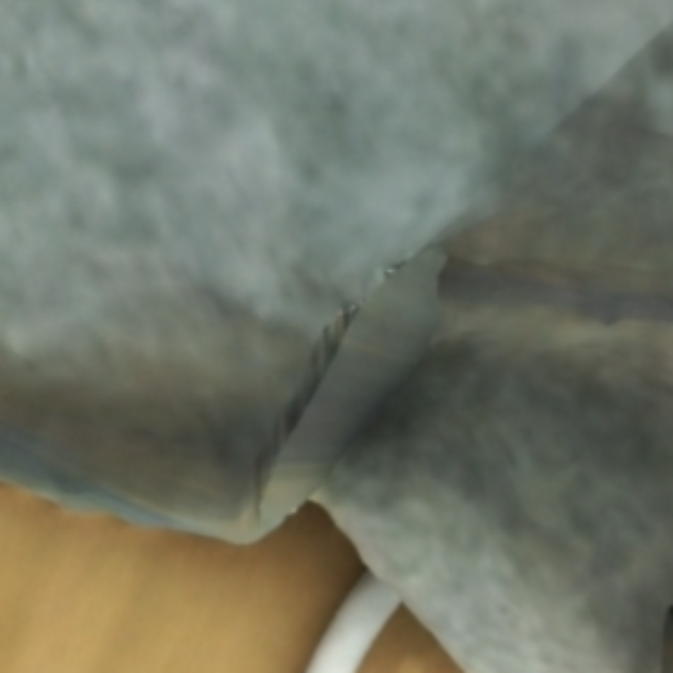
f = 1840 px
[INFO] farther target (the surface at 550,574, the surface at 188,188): The surface at 550,574.
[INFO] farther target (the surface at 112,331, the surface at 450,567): The surface at 450,567.
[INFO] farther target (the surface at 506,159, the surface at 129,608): The surface at 129,608.
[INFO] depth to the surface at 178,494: 17 centimetres.
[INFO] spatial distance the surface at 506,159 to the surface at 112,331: 3 centimetres.
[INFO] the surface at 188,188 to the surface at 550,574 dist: 7 centimetres.
